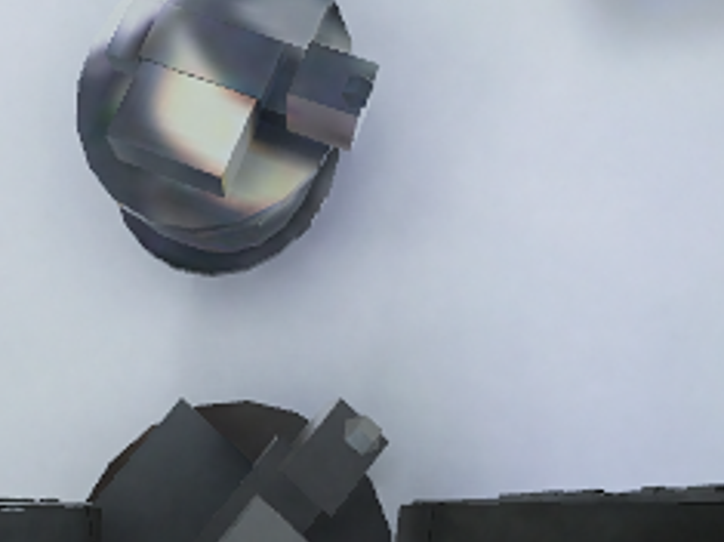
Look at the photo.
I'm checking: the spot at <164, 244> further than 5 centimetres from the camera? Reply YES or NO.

YES

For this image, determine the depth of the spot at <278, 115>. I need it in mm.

I'd estimate 81 millimetres.

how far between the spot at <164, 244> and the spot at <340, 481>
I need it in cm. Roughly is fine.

Around 5 centimetres, point to point.

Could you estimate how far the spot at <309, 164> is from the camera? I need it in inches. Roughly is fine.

Approximately 3 inches.

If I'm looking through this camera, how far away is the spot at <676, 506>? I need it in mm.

Roughly 31 millimetres from the viewpoint.

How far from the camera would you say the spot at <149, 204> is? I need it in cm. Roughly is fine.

Around 8 centimetres.

